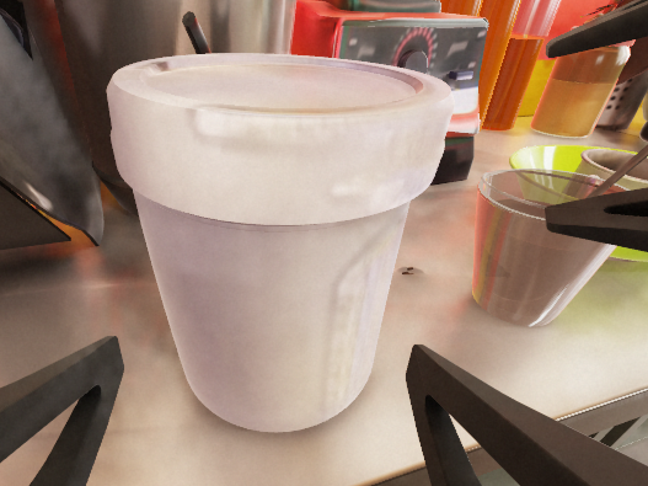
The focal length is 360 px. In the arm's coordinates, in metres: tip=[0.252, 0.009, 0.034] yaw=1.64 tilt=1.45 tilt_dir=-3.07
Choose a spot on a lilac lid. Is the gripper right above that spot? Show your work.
Lilac lid: at (208, 156)
Where the gripper would land: (265, 476)
Offset right in the image: about -0.016 m
Offset up in the image: about 0.017 m
Image right, in the arm's axes = (cos(yaw), sin(yaw)) = (cos(1.64), sin(1.64)) = (-0.069, 0.998)
Image up, in the arm's axes = (-sin(yaw), cos(yaw)) = (-0.998, -0.069)
Move = offset right * image right + offset up * image up = -0.016 * (-0.069, 0.998) + 0.017 * (-0.998, -0.069) = (-0.016, -0.017) m
Goal = tip + move = (0.252, 0.009) + (-0.016, -0.017) = (0.236, -0.008) m
Length of the move = sqrt((-0.016)^2 + (-0.017)^2) = 0.023 m
Lined up (within 0.02 m)? 0.023 >= 0.02, so no
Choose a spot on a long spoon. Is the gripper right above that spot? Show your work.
Long spoon: at (632, 163)
Where the gripper would land: (265, 476)
Offset right in the image: about 0.208 m
Offset up in the image: about 0.133 m
Image right, in the arm's axes = (cos(yaw), sin(yaw)) = (cos(1.64), sin(1.64)) = (-0.069, 0.998)
Image up, in the arm's axes = (-sin(yaw), cos(yaw)) = (-0.998, -0.069)
Move = offset right * image right + offset up * image up = 0.208 * (-0.069, 0.998) + 0.133 * (-0.998, -0.069) = (-0.147, 0.198) m
Goal = tip + move = (0.252, 0.009) + (-0.147, 0.198) = (0.105, 0.207) m
Length of the move = sqrt((-0.147)^2 + 0.198^2) = 0.247 m
Lined up (within 0.02 m)? 0.247 >= 0.02, so no
